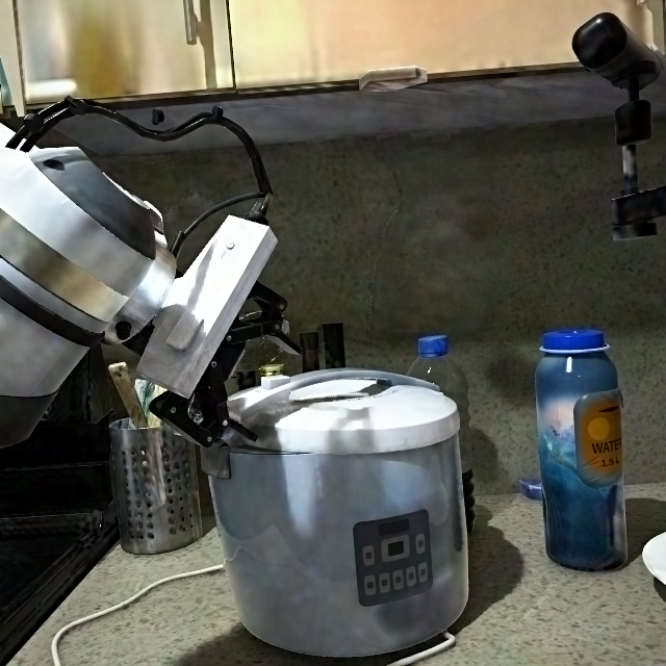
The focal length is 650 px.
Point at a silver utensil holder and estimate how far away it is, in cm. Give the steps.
Location: (141, 439)
Endpoints: (150, 427), (163, 553)
Apparent size = sqrt((163 - 150)^2 + (553 - 427)^2) = 127 px
Actual size: about 17.9 cm
Depth = focal length * actual size / apparent size = 650 * 17.9 / 127 = 91.6 cm
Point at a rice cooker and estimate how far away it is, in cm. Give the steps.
Location: (340, 575)
Endpoints: (325, 369), (344, 656)
Apparent size = sqrt((344 - 325)^2 + (656 - 369)^2) = 288 px
Actual size: about 27.4 cm
Depth = focal length * actual size / apparent size = 650 * 27.4 / 288 = 61.8 cm
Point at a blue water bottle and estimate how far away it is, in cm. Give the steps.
Location: (591, 508)
Endpoints: (575, 329), (590, 572)
Apparent size = sqrt((590 - 575)^2 + (572 - 329)^2) = 243 px
Actual size: about 28.0 cm
Depth = focal length * actual size / apparent size = 650 * 28.0 / 243 = 74.9 cm
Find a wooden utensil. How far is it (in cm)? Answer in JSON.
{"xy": [131, 406], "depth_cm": 88.8}
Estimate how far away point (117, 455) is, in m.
0.920
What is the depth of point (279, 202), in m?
1.030
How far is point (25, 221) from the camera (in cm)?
33.6
